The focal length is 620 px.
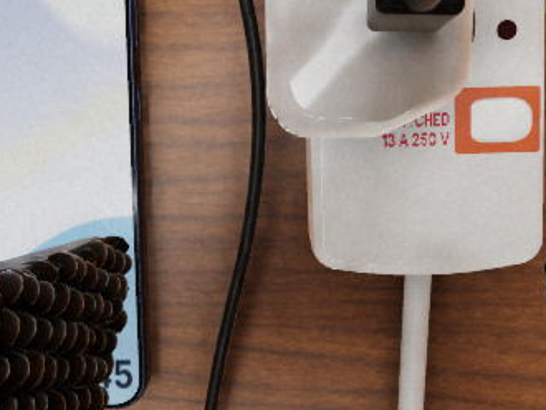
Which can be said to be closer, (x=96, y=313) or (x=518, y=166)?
(x=96, y=313)

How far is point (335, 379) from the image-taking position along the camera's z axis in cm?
20.2

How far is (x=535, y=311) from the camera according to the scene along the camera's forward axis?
0.639ft

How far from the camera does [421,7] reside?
0.103m

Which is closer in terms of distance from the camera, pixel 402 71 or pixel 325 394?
pixel 402 71

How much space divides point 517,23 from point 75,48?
0.125 m

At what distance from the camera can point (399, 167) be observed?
164 millimetres

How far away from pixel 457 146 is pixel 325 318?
0.237 ft

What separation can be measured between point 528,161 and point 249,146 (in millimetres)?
83

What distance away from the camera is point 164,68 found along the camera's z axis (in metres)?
0.193

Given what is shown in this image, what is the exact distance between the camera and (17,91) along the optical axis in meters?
0.187

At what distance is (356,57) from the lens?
0.431 feet

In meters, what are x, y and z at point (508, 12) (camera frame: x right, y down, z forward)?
(0.062, -0.051, 0.157)

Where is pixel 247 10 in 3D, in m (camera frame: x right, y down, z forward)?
(-0.007, -0.052, 0.163)

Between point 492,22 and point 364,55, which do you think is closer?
point 364,55

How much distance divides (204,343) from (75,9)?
0.110 m

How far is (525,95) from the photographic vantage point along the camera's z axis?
6.25 inches
